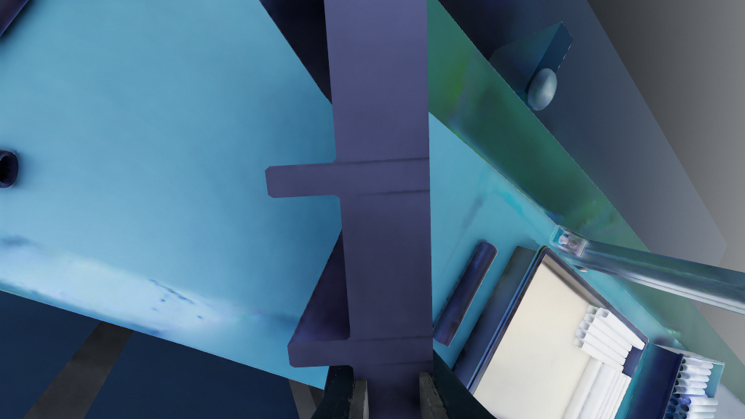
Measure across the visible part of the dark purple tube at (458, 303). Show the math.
Physical size ~ 17.7 cm
Endpoints: (438, 342), (490, 243)
Size in the image = sqrt((490 - 438)**2 + (342 - 243)**2) = 112 px
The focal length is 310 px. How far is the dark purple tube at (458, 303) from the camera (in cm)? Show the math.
Distance from the camera = focal length * physical size / size in the image = 310 * 17.7 / 112 = 49.0 cm
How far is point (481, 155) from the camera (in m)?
0.591
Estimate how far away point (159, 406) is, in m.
1.082
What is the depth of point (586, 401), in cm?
65.9
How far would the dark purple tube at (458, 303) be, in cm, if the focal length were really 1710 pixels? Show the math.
Distance from the camera = focal length * physical size / size in the image = 1710 * 17.7 / 112 = 270.2 cm
